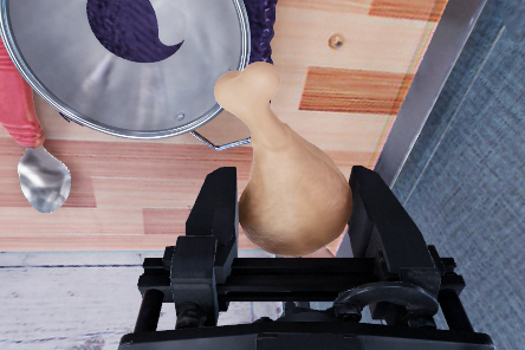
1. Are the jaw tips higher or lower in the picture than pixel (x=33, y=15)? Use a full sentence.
The jaw tips are lower in the picture.
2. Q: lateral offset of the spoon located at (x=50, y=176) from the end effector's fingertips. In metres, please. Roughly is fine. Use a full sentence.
To line the gripper up with the spoon located at (x=50, y=176), it needs to move 0.15 m left.
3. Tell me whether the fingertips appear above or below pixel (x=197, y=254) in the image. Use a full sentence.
In the image, the fingertips are above pixel (x=197, y=254).
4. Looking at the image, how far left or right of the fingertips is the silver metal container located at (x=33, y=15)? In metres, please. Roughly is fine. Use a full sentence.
To be in line with the silver metal container located at (x=33, y=15), the fingertips should slide 0.11 m left.
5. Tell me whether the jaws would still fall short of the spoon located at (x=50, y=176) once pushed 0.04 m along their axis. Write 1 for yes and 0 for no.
1
